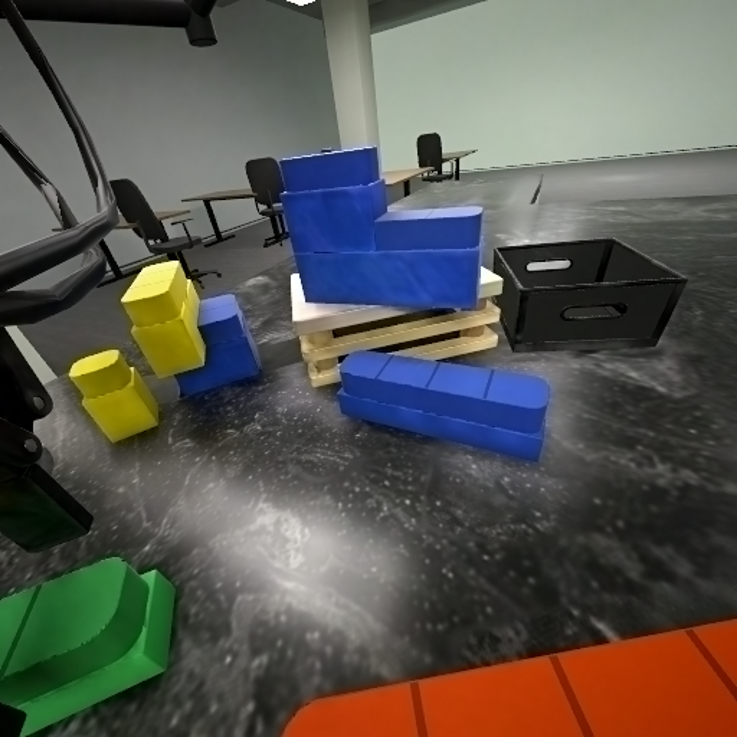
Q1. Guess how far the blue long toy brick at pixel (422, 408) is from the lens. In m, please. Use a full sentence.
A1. The blue long toy brick at pixel (422, 408) lies at roughly 0.198 meters from the camera.

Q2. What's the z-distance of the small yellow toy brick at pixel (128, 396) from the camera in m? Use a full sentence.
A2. The estimated depth of the small yellow toy brick at pixel (128, 396) from the camera is 0.230 meters.

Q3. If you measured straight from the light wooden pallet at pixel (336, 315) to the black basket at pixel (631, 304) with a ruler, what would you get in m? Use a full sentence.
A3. As the crow flies, the light wooden pallet at pixel (336, 315) to the black basket at pixel (631, 304) is 0.211 meters.

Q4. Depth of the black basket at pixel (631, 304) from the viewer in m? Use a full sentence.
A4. The black basket at pixel (631, 304) sits 0.238 meters from the camera.

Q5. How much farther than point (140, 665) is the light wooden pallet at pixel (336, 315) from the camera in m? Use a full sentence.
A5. Measured from the camera, the light wooden pallet at pixel (336, 315) sits behind point (140, 665) by 0.116 meters.

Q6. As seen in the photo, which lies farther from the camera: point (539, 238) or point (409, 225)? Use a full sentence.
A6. Between point (539, 238) and point (409, 225), the more distant from the lens is point (539, 238).

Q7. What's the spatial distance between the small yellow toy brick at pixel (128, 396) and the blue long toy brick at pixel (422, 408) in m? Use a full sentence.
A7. The distance from the small yellow toy brick at pixel (128, 396) to the blue long toy brick at pixel (422, 408) is 0.201 meters.

